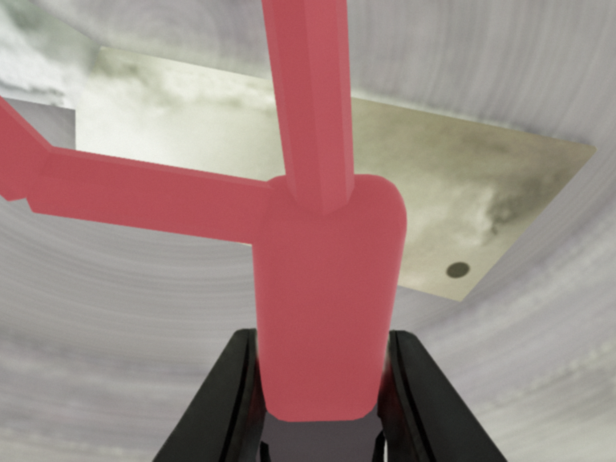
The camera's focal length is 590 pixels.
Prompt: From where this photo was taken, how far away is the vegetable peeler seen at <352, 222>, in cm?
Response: 6.0cm

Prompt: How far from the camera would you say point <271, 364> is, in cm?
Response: 7.6cm

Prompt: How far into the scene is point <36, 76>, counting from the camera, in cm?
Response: 17.9cm

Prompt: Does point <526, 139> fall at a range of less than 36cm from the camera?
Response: yes

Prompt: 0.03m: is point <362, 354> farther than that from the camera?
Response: yes

